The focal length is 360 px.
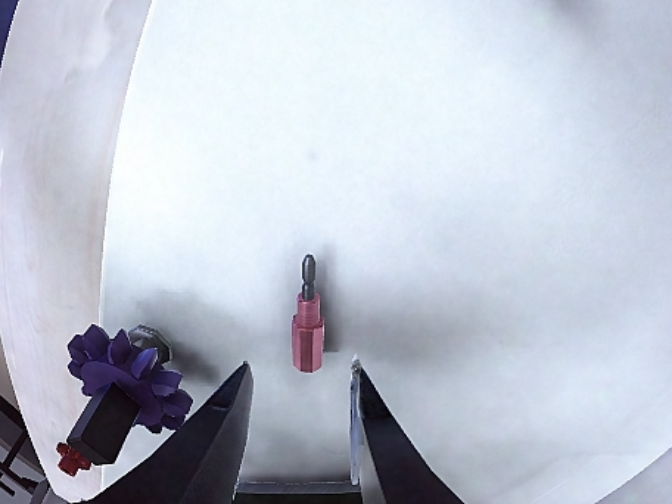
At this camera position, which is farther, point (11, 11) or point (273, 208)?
point (11, 11)

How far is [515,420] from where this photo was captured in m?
0.149

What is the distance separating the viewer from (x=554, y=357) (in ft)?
0.420

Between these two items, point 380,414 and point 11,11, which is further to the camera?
point 11,11

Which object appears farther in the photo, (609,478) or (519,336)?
(609,478)

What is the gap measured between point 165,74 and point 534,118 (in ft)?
0.340

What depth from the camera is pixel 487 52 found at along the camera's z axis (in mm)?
78

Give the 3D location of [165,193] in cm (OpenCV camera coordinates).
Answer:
(-5.2, -1.7, 10.1)

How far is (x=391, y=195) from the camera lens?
9.9cm

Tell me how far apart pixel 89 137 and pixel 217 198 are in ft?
0.364

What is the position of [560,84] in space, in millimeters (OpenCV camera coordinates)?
(63, -46, 80)

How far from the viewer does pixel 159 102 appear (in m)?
0.088

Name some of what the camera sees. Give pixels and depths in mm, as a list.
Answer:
- purple gear (148, 400): 104 mm
- pink cylinder (308, 336): 111 mm

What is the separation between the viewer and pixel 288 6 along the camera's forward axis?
76mm

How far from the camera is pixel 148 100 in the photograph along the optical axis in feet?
0.288

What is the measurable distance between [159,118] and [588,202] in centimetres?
13.4

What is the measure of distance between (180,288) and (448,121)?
0.100 metres

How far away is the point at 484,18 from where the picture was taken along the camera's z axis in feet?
0.243
